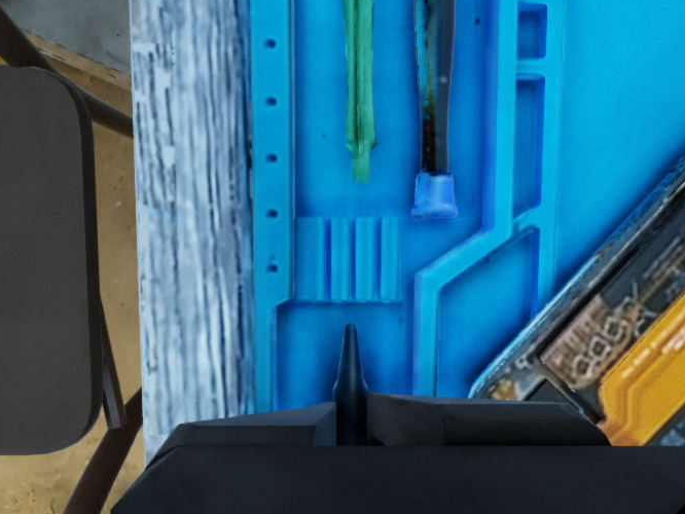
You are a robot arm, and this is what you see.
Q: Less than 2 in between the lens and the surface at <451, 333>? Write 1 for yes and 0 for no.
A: 0
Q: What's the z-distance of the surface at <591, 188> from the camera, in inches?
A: 5.2
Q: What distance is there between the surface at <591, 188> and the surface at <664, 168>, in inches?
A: 0.9
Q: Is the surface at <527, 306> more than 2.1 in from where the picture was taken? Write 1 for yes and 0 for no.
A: 1
